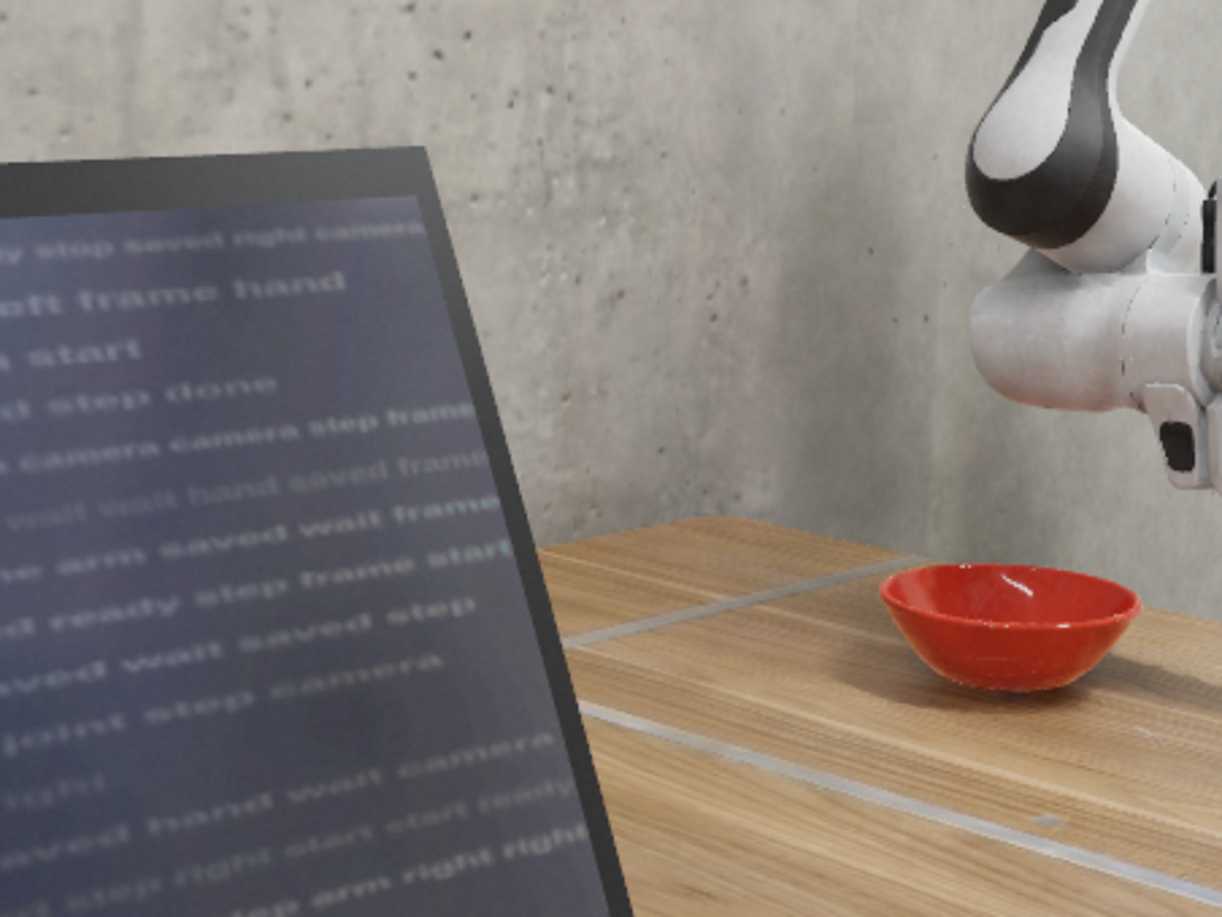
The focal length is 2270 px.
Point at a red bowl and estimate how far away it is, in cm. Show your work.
Location: (1063, 615)
Edges: (895, 619), (1121, 635)
Span in pixels = sqrt((1121 - 895)^2 + (635 - 619)^2) = 227 px
Physical span: about 13.7 cm
Depth = focal length * physical span / span in pixels = 2270 * 13.7 / 227 = 137.0 cm
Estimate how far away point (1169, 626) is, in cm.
156.5
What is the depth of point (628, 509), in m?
1.84
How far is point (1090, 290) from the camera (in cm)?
141.6
